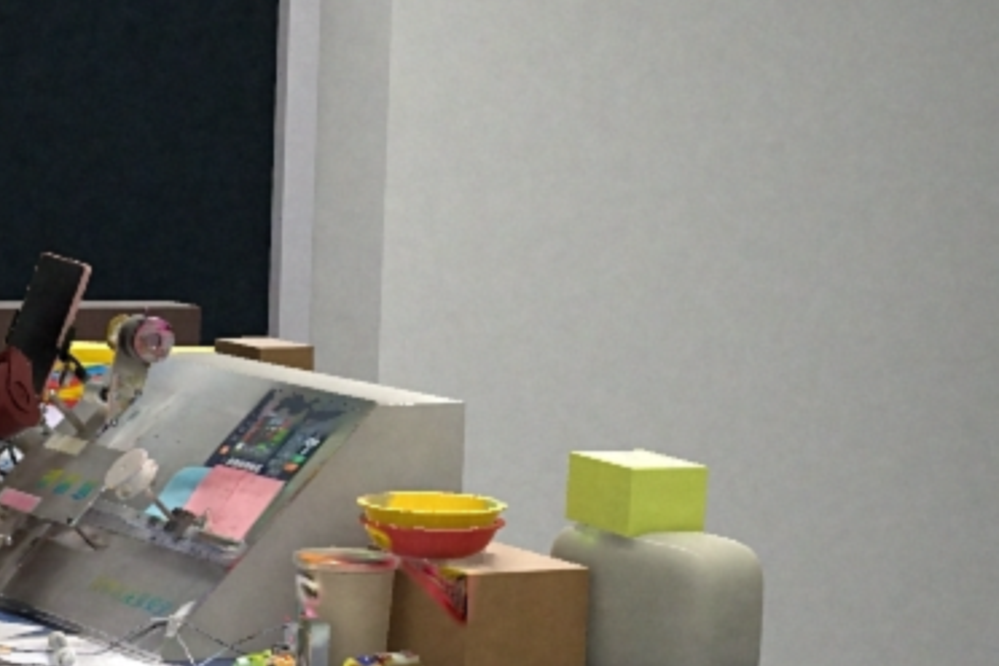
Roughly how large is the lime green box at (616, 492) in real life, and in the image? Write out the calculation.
True span ~ 13.5 cm
Edges: (567, 489), (705, 499)
Apparent span = sqrt((705 - 567)**2 + (499 - 489)**2) = 138 px
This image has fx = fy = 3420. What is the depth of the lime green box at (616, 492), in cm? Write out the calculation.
Distance from the camera = focal length * true span / apparent span = 3420 * 13.5 / 138 = 334.6 cm
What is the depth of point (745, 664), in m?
3.138
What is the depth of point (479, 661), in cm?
314.5
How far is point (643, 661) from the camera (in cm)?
314.9
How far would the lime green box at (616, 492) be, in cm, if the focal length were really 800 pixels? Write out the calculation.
Distance from the camera = focal length * true span / apparent span = 800 * 13.5 / 138 = 78.3 cm
